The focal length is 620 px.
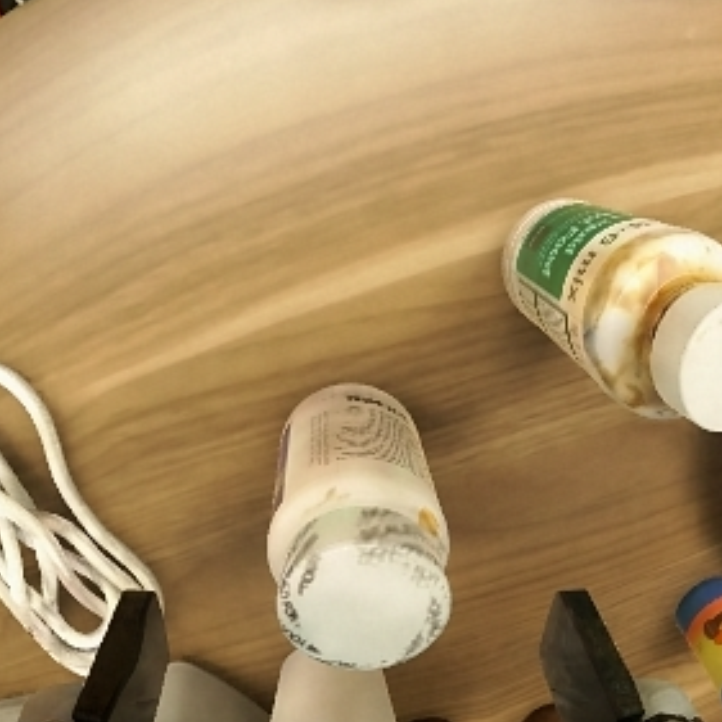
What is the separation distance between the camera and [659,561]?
9.17 inches

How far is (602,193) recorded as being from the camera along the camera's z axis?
18.2 centimetres

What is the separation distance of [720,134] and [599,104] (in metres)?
0.047

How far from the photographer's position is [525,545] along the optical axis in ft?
0.738

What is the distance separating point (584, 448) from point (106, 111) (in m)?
0.195

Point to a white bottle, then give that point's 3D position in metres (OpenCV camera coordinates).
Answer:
(353, 468), at (-0.002, 0.025, 0.143)

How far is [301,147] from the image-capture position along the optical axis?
0.174m

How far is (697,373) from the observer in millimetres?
99

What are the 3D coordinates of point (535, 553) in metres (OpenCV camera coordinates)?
(0.070, 0.074, 0.227)

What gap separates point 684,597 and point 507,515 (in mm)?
107

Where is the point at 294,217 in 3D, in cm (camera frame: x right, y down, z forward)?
(-2.0, -4.3, 18.0)

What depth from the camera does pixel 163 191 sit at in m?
0.175

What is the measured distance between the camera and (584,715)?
96 mm

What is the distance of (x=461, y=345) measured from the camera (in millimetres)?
197

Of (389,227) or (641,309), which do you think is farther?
(389,227)

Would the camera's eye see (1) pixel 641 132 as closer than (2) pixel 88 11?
No

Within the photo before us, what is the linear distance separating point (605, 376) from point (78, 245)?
0.155m

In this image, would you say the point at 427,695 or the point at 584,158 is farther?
the point at 427,695
